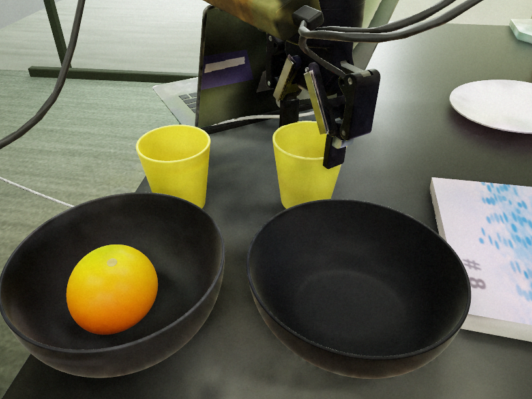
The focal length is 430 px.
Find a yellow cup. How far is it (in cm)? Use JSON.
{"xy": [175, 148], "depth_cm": 50.9}
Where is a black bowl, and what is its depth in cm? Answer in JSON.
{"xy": [353, 318], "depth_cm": 37.3}
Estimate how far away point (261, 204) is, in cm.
51.3
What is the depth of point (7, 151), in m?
2.008
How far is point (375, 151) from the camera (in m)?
0.608
